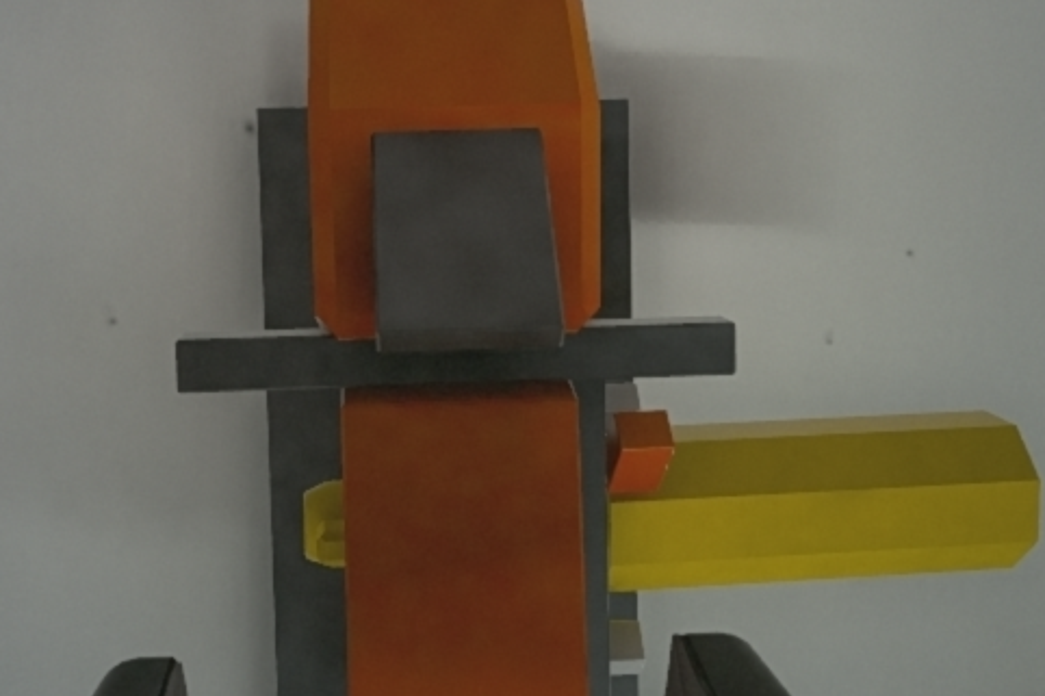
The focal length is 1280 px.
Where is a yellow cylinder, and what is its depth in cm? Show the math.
Location: (913, 471)
Opposite edges: (823, 419), (823, 578)
Apparent size = 578 − 419 = 159 px
Actual size ≈ 1.9 cm
Distance = focal length × actual size ÷ apparent size = 1280 × 1.9 ÷ 159 = 15.3 cm
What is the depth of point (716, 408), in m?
0.20
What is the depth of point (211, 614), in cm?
20.4
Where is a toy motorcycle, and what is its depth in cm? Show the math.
Location: (469, 640)
Opposite edges: (182, 334), (734, 334)
Apparent size = 734 − 182 = 552 px
Actual size ≈ 5.2 cm
Distance = focal length × actual size ÷ apparent size = 1280 × 5.2 ÷ 552 = 12.1 cm
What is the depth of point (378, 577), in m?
0.12
